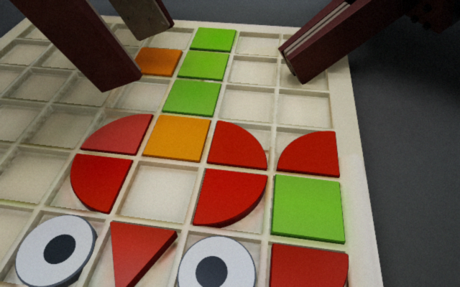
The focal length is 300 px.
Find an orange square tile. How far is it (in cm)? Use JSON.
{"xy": [162, 64], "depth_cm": 17.5}
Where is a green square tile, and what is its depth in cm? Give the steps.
Position in the image: (312, 210)
Edges: (272, 204), (342, 213)
Size in pixels = sqrt((342 - 272)^2 + (213 - 204)^2) = 71 px
Physical size ≈ 2.6 cm
Depth = focal length * physical size / size in pixels = 300 * 2.6 / 71 = 11.0 cm
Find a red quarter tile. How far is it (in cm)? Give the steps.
Position in the image: (215, 200)
Edges: (199, 196), (257, 203)
Size in pixels = sqrt((257 - 199)^2 + (203 - 196)^2) = 58 px
Physical size ≈ 2.3 cm
Depth = focal length * physical size / size in pixels = 300 * 2.3 / 58 = 11.9 cm
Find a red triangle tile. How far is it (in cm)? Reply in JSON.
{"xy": [129, 262], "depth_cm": 10.1}
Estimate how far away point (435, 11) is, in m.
0.143
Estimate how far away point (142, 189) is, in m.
0.125
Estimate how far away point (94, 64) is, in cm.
12.7
